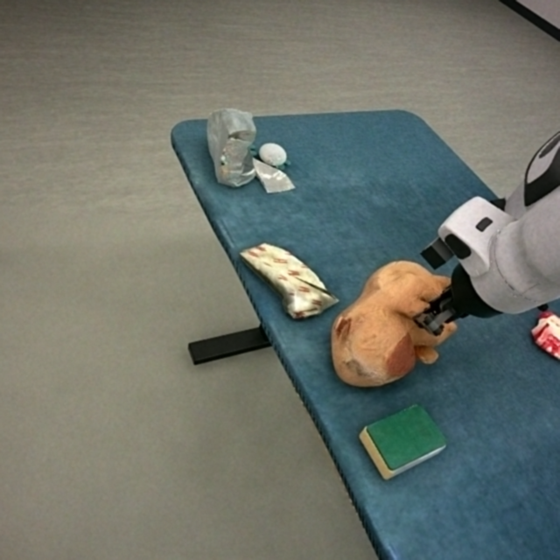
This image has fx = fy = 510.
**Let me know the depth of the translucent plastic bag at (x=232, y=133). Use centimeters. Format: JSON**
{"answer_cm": 94}

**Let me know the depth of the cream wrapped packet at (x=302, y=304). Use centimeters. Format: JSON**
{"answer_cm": 85}

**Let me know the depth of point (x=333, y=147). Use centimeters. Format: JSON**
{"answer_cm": 122}

